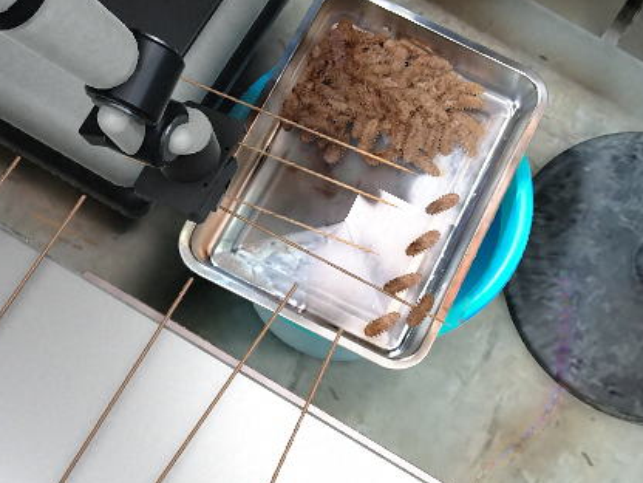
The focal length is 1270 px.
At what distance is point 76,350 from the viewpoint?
0.876m

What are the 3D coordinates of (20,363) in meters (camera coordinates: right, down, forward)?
(-0.206, 0.083, 0.869)

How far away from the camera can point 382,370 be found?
5.635 feet

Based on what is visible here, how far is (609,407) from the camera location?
5.616ft

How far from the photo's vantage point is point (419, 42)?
4.890 feet

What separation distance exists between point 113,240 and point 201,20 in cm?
33.0

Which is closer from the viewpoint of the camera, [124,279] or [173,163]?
[173,163]

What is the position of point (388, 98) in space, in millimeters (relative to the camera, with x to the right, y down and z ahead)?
(78, -165, 1467)

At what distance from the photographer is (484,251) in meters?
1.537

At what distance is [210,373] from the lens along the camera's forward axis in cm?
88.1

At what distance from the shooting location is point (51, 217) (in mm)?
1742

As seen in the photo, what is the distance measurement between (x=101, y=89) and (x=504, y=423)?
924 millimetres

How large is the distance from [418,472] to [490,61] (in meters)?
0.670

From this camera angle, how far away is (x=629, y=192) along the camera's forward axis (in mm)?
1792

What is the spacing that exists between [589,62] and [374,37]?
0.525 metres

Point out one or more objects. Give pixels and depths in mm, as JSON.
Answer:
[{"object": "skewer", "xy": [419, 305], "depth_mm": 1208}]

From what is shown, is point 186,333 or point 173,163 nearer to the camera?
point 186,333

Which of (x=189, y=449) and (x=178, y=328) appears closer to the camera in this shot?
(x=189, y=449)
